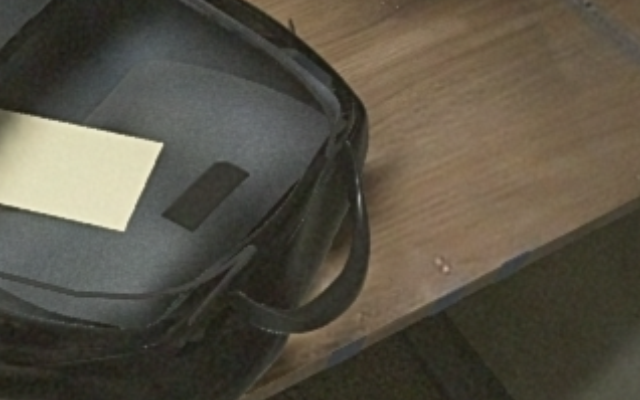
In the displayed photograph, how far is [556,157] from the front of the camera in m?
0.858

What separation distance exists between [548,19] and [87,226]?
1.664ft

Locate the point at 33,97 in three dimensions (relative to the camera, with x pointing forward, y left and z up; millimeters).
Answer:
(755, 220, 79)

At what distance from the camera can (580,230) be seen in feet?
2.709

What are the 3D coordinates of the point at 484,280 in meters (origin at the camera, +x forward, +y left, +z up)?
(0.780, -0.122, -0.062)

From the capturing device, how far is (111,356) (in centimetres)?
55.1

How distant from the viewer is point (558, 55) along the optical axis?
936 mm

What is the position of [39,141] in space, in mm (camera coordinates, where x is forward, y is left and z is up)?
(699, 199, 42)

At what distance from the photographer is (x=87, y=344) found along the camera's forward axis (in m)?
0.541

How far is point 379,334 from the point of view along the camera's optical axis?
73.5 cm

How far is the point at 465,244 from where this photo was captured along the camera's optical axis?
0.785 metres

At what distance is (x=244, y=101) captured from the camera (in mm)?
735

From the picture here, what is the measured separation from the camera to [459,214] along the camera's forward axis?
0.803m
